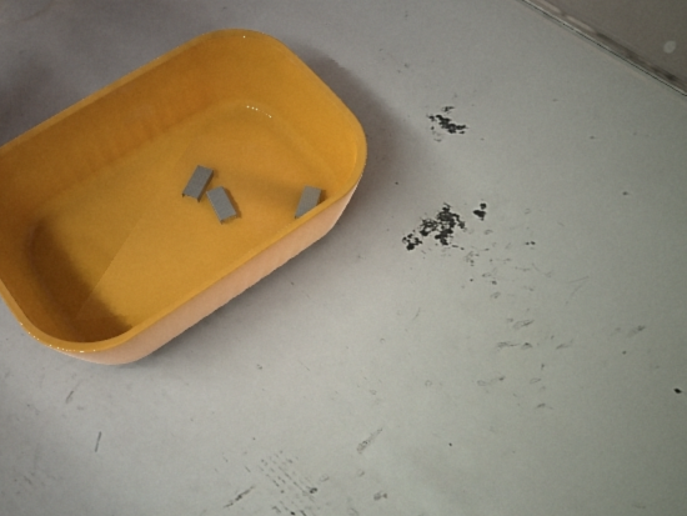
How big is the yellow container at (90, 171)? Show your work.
Physical size ≈ 24.8 cm
Opposite edges: (2, 298), (324, 83)
Apparent size = √((324 - 2)² + (298 - 83)²) = 387 px
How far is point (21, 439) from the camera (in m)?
0.42
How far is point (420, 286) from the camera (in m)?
0.46
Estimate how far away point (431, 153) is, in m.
0.51
